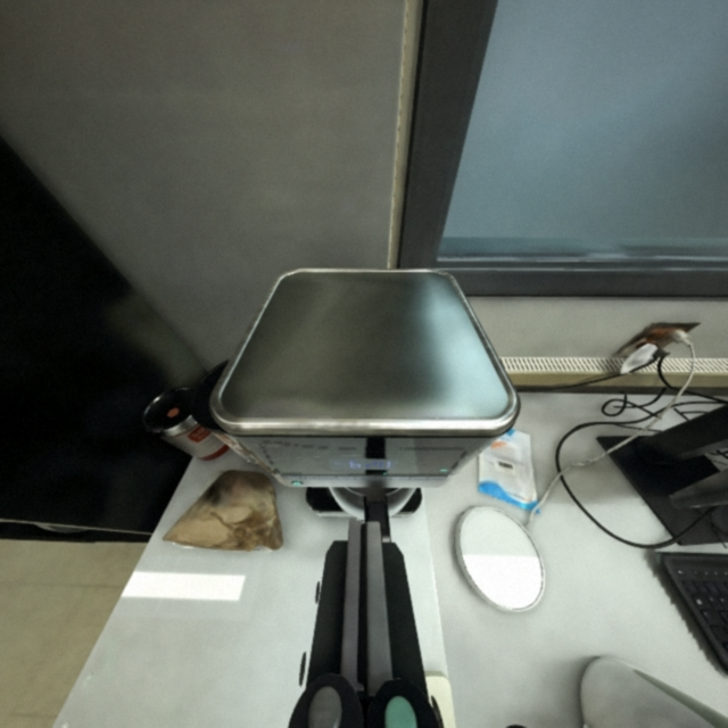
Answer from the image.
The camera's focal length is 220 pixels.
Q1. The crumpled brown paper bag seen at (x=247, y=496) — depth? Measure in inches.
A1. 14.3in

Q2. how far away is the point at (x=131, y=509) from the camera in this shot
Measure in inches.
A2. 14.2in

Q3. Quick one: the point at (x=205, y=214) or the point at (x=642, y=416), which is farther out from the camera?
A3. The point at (x=642, y=416)

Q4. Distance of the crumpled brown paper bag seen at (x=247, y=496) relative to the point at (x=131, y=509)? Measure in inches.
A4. 7.6in

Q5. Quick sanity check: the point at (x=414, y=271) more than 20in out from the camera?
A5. No

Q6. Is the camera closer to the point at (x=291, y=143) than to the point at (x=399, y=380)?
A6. No

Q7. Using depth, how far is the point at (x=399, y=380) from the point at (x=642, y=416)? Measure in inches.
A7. 38.7in

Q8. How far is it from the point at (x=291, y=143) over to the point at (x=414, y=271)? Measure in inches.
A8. 7.6in

